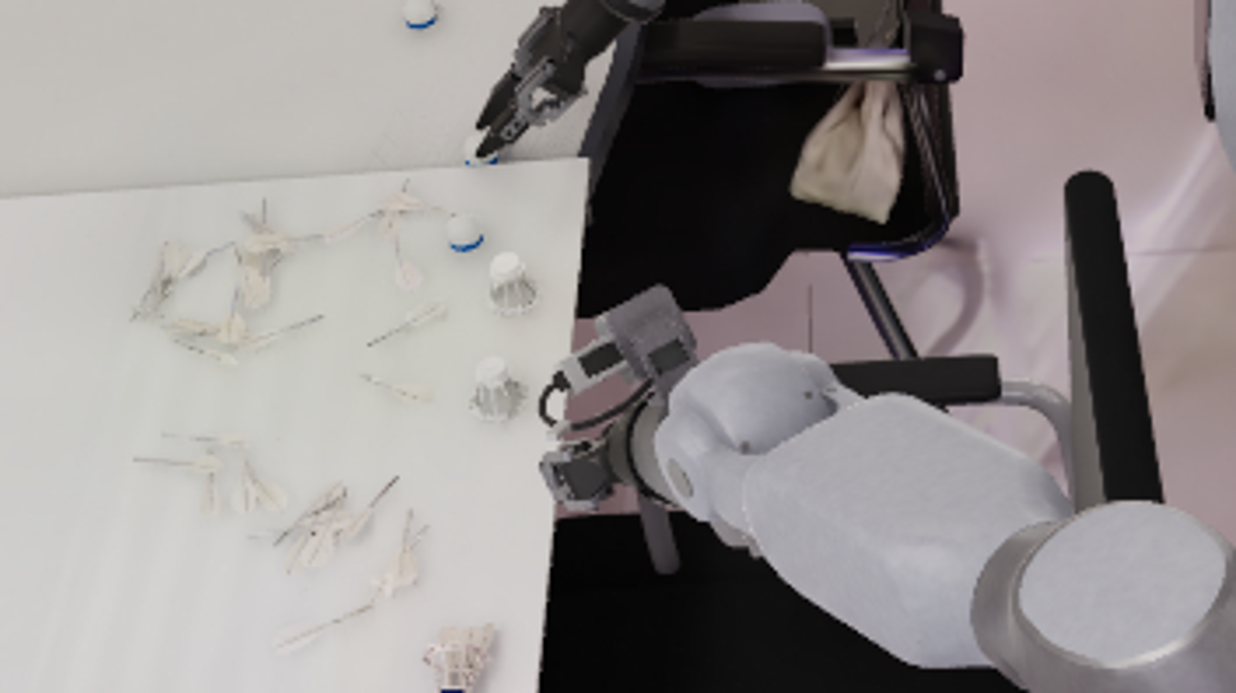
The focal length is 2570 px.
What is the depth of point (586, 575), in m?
2.071
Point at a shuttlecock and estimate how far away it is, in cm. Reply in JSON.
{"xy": [467, 645], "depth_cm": 161.8}
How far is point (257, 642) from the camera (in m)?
1.700
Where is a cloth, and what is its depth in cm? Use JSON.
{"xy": [863, 176], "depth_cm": 234.9}
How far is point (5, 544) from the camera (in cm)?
180.8
